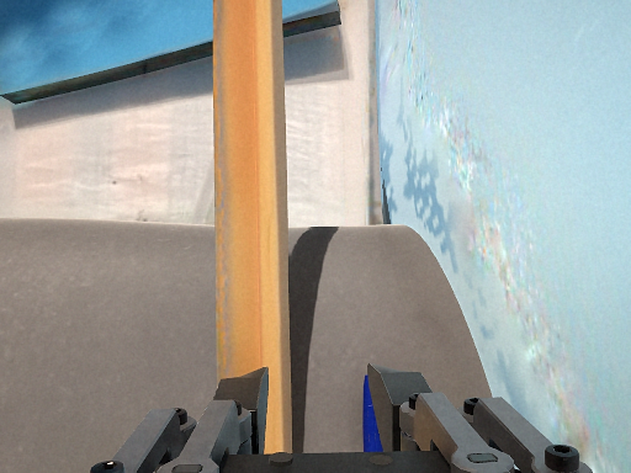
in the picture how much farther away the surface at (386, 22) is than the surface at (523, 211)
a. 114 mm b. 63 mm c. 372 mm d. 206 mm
d
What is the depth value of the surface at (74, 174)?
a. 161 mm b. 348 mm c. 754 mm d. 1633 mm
c
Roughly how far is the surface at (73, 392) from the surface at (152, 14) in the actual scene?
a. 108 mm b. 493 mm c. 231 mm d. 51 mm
b
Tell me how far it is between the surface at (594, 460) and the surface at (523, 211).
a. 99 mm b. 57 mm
a
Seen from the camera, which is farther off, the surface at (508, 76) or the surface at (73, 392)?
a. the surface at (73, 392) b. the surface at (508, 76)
a
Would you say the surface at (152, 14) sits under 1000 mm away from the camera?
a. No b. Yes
b
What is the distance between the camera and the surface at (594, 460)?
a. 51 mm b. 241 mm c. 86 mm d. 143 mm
b
